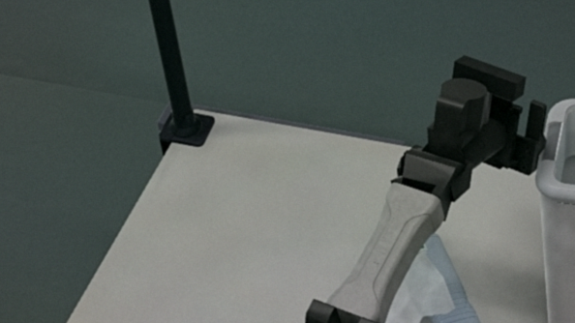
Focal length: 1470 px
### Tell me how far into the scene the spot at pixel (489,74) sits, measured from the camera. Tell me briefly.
Approximately 6.0 ft.

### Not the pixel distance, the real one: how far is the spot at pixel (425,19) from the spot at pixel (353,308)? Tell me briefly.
It comes to 7.6 ft.

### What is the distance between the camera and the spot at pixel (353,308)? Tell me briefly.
Maybe 5.5 ft.

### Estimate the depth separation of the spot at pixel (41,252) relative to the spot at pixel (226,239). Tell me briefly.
3.5 ft more distance.

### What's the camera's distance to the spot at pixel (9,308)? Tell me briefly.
The spot at pixel (9,308) sits about 10.9 ft away.

